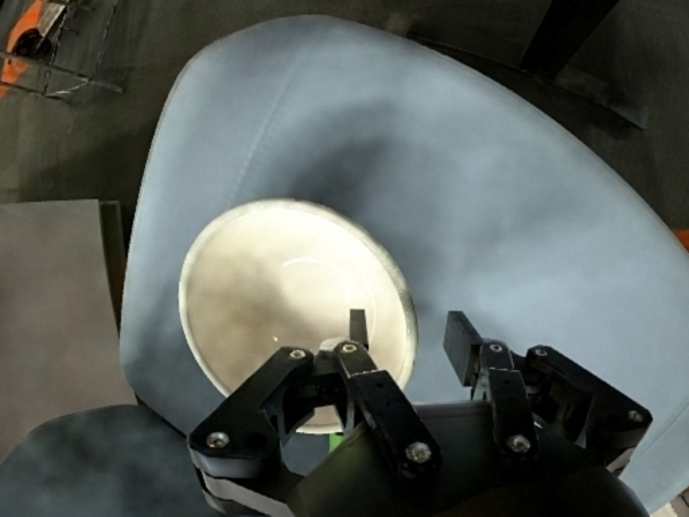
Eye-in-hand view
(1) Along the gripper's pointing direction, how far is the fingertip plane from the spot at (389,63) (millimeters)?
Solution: 55 mm
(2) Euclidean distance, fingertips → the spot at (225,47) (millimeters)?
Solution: 191 mm
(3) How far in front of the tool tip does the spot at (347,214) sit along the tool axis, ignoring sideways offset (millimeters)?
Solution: 49 mm
